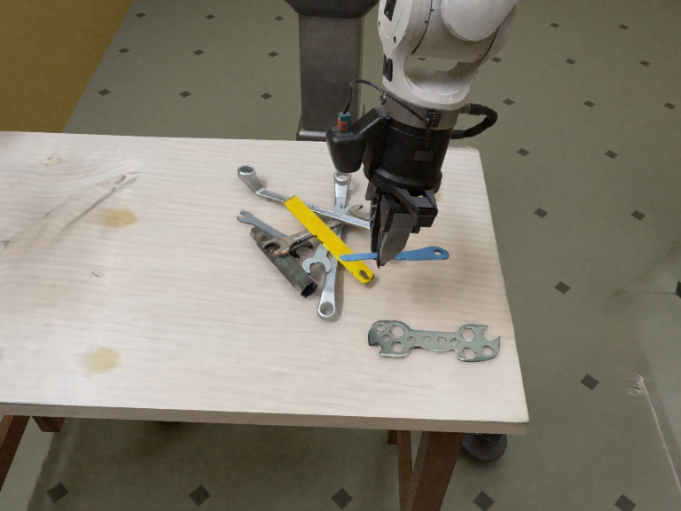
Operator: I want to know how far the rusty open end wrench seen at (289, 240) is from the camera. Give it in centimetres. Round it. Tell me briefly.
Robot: Approximately 77 centimeters.
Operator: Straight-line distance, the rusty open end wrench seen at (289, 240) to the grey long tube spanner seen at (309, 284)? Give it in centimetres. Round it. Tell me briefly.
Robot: Roughly 7 centimeters in a straight line.
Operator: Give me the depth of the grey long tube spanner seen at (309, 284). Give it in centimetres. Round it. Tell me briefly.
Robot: Close to 73 centimeters.
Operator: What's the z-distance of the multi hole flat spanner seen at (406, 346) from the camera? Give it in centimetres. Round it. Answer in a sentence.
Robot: The camera is 70 centimeters from the multi hole flat spanner seen at (406, 346).
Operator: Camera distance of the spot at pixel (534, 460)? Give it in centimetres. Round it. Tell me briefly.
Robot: Depth: 139 centimeters.
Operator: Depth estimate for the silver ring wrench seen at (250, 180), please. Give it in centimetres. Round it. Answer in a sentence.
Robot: The camera is 86 centimeters from the silver ring wrench seen at (250, 180).
